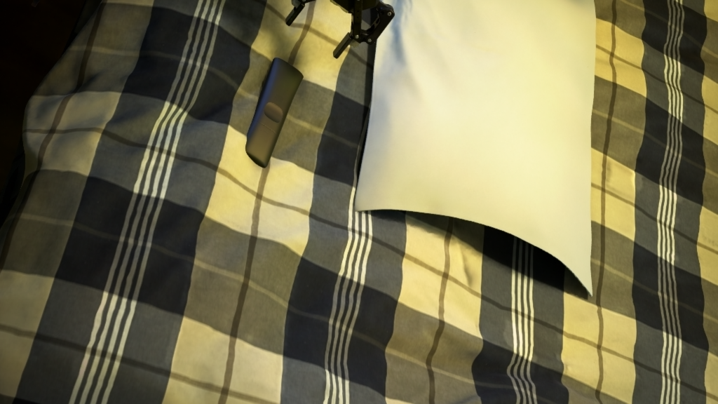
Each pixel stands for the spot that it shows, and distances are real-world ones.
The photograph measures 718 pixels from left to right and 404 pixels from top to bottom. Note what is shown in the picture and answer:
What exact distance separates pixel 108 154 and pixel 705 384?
3.537 ft

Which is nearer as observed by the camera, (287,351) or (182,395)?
(182,395)

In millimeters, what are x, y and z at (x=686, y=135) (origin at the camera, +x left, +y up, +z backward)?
(-618, 127, -2194)

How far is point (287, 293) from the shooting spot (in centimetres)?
153.1

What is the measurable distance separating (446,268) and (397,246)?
3.55 inches

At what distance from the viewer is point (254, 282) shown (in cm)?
149.2

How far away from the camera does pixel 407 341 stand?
1.61 metres

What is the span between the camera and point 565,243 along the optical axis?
70.91 inches

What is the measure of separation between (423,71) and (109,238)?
0.58 meters

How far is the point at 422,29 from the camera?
180.6cm

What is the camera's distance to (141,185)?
147.6 centimetres

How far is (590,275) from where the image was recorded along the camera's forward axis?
188.2cm

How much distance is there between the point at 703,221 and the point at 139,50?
3.639 ft

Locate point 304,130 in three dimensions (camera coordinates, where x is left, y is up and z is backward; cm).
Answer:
(7.9, 10.5, -169.2)

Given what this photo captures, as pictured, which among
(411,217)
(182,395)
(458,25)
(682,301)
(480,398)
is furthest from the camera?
(682,301)

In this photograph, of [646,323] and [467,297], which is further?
[646,323]

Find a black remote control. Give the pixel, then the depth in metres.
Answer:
(276, 89), 1.664 metres

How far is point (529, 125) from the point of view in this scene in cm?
180.7
